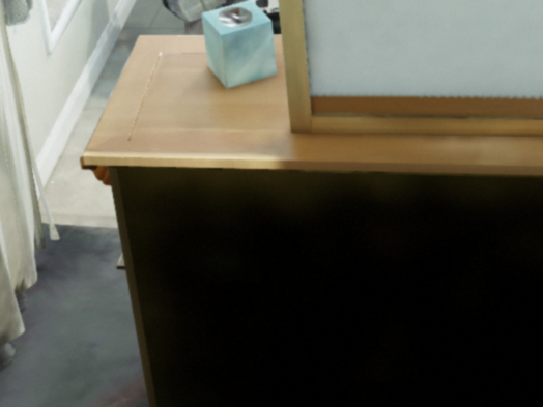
* **camera depth of the light blue tissue box at (x=228, y=35):** 2.63 m
* **camera depth of point (x=488, y=354):** 2.68 m
* **camera depth of point (x=197, y=258):** 2.65 m
* **camera depth of point (x=176, y=258):** 2.66 m
* **camera depth of point (x=192, y=357):** 2.82 m
